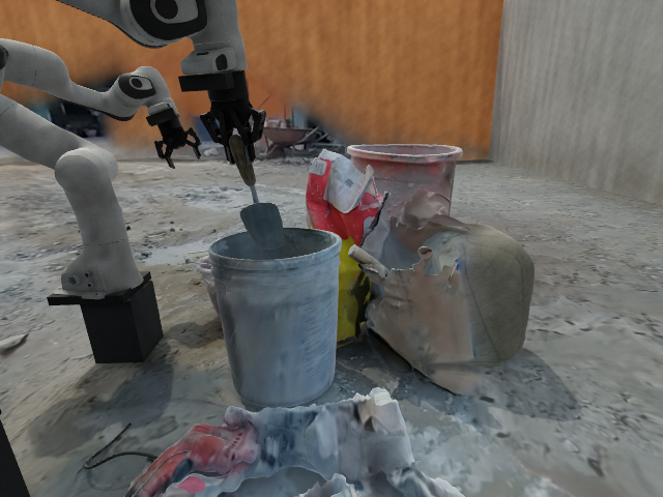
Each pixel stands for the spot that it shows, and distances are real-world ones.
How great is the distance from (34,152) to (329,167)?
723 millimetres

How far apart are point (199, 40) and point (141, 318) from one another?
0.803 metres

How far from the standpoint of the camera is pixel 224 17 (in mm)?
659

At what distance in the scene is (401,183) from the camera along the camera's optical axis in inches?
55.11

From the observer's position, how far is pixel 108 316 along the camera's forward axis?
1.103 m

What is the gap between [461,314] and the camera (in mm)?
936

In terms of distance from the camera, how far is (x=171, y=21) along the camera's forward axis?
612 millimetres

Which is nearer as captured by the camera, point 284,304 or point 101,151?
point 284,304

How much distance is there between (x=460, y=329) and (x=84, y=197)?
983 millimetres

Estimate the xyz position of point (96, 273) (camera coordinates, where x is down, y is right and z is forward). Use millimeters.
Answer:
(69, -631, 1064)

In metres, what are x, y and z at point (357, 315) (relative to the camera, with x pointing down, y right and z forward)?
(0.197, 0.079, 1.137)

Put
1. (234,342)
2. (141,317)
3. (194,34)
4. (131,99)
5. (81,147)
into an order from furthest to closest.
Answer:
(131,99), (141,317), (81,147), (234,342), (194,34)

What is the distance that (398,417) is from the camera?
2.159 feet

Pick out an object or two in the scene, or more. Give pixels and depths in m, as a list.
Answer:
- large grey mortar bucket [266, 313]: 0.828 m
- crumpled cement bag [339, 450]: 0.673 m
- large grey-brown sack [468, 285]: 0.911 m
- trowel [268, 226]: 0.907 m

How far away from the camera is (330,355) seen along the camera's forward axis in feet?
3.138

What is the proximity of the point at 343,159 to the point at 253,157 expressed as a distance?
13.39 inches

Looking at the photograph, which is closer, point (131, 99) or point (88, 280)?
point (88, 280)

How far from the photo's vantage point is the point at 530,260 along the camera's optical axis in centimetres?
91.2
